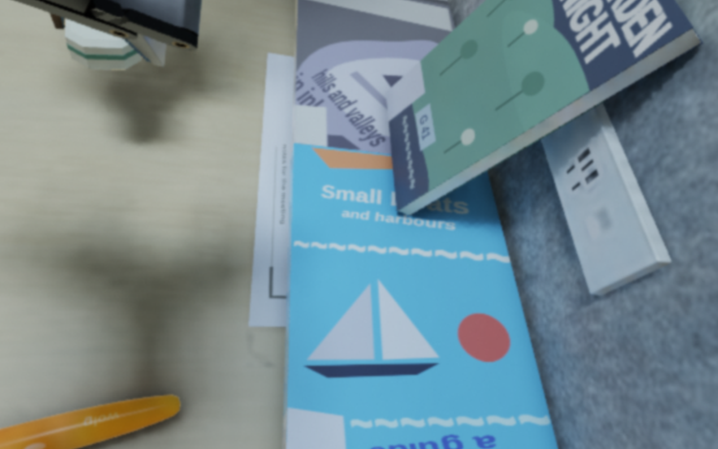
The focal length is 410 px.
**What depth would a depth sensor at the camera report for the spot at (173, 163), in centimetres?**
34.7cm

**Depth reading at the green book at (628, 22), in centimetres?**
22.8cm

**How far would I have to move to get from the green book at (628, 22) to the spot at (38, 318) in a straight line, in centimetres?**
39.7cm

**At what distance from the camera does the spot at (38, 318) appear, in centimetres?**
26.8cm

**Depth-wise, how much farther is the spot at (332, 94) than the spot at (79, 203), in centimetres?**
8.6cm

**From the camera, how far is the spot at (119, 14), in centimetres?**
12.6cm

